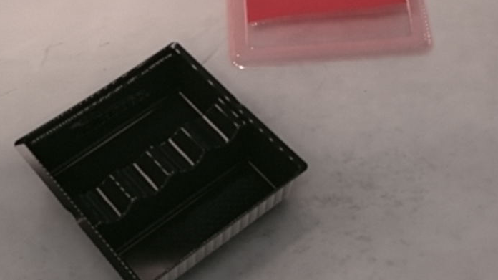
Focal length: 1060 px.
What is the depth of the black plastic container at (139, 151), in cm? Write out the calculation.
True span ≈ 14.5 cm
Edge pixels: (79, 226), (236, 98)
Apparent span = √((236 − 79)² + (226 − 98)²) = 203 px
Distance from the camera = focal length × true span / apparent span = 1060 × 14.5 / 203 = 75.7 cm
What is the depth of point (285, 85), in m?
0.82
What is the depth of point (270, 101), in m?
0.81
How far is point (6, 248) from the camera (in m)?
0.74
